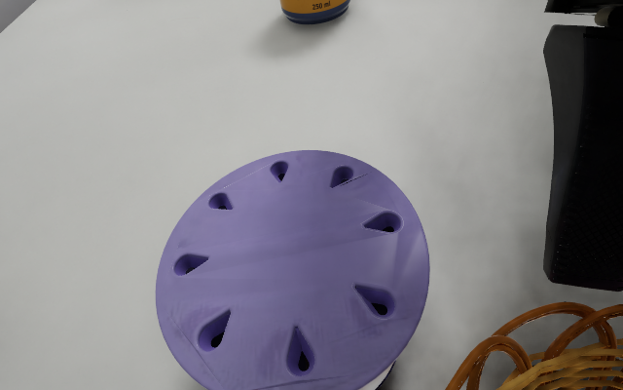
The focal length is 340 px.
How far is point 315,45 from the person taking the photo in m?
0.276

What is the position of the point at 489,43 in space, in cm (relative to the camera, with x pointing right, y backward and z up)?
(12.5, -24.2, 10.7)

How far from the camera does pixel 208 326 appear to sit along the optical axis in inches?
3.31

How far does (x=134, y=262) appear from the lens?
0.167 m

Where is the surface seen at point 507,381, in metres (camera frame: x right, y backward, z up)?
(0.050, -0.087, -0.047)

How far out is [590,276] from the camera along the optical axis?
10.1 cm

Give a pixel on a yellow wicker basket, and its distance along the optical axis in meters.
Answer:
(582, 360), 0.092 meters

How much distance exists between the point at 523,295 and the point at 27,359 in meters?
0.202

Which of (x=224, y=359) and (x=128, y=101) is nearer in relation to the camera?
(x=224, y=359)

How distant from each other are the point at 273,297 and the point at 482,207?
117 mm

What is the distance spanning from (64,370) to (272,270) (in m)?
0.114

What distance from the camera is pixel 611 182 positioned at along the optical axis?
89 mm

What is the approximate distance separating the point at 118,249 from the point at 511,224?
187 millimetres

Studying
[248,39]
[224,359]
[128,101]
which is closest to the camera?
[224,359]

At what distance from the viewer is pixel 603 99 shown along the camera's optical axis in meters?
0.080

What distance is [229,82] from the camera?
10.22 inches

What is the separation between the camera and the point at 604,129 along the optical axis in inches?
3.25

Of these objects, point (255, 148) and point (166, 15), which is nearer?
point (255, 148)
